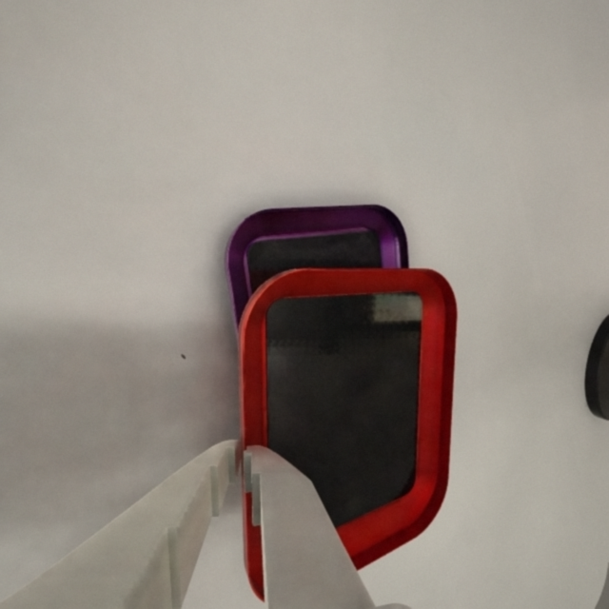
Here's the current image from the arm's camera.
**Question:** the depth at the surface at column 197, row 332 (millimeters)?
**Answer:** 116 millimetres

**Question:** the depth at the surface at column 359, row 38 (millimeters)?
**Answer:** 136 millimetres

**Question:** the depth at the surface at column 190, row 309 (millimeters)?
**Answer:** 114 millimetres

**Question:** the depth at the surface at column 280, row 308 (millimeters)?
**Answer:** 96 millimetres

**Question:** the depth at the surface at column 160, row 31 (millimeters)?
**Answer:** 101 millimetres

